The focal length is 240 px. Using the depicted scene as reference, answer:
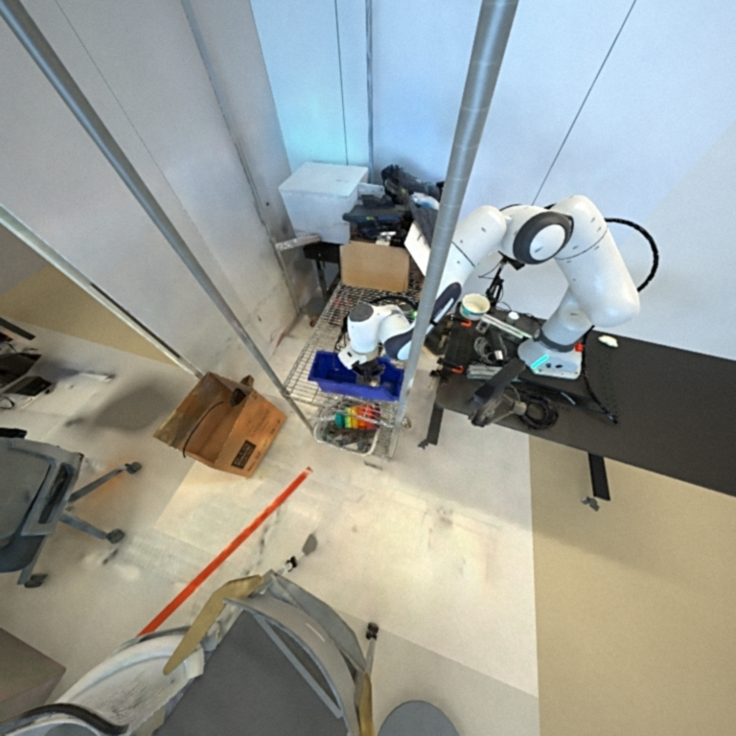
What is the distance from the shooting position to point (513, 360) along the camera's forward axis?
0.680 metres

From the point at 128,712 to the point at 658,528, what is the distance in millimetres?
2291

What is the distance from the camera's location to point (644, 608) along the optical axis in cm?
116.3

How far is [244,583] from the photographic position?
723mm

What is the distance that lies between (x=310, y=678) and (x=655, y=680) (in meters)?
1.522

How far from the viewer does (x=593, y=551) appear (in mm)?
1280

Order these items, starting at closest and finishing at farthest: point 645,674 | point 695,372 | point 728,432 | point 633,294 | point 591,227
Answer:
point 591,227
point 633,294
point 728,432
point 695,372
point 645,674

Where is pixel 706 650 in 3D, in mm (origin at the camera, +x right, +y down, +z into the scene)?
(1527, 1272, 1087)

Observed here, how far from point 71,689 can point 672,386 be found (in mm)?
2202

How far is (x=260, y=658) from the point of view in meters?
0.764

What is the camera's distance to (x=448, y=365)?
0.999 m

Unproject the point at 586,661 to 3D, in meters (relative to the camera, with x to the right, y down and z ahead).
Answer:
(0.974, 1.312, 1.077)

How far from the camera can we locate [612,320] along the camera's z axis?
2.050 ft

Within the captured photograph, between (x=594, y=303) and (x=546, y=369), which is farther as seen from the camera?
(x=546, y=369)

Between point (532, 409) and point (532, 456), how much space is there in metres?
0.853

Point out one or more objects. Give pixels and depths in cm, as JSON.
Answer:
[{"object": "carton", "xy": [231, 436], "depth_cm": 123.6}, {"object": "brown cardboard box", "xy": [388, 274], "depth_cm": 128.2}, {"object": "grey chair", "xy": [303, 682], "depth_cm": 73.6}, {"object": "office chair", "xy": [54, 473], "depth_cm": 110.3}]

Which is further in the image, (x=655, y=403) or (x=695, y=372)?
(x=695, y=372)

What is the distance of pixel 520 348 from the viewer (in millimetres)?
973
